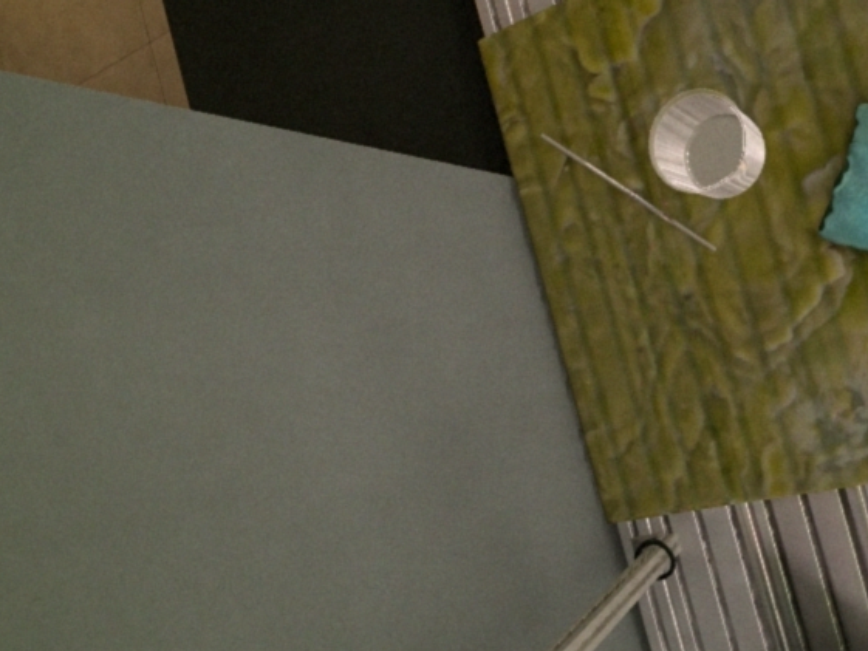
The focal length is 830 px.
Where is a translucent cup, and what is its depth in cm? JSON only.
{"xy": [698, 146], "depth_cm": 89.5}
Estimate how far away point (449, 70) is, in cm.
108.6
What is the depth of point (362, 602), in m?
0.594
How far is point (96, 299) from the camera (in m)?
0.470
